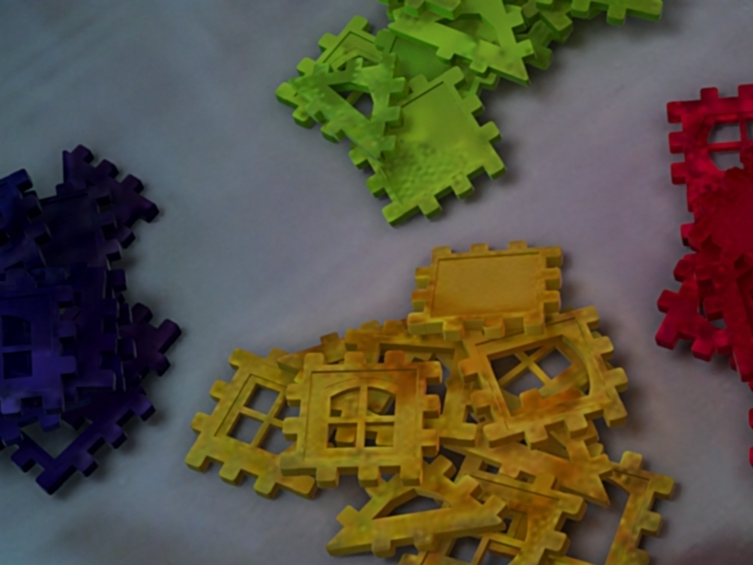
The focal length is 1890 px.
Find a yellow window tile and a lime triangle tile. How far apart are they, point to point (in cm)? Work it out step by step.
Yellow window tile: at (404, 461), depth ~ 64.2 cm
Lime triangle tile: at (351, 123), depth ~ 72.7 cm
Offset across the image ~ 12.8 cm
Depth offset = 72.7 - 64.2 = 8.5 cm
Distance = sqrt(offset across the image**2 + depth offset**2) = sqrt(12.8**2 + 8.5**2) = 15.4 cm
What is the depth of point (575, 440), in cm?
65.2
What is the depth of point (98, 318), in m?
0.68
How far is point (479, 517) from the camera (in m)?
0.64
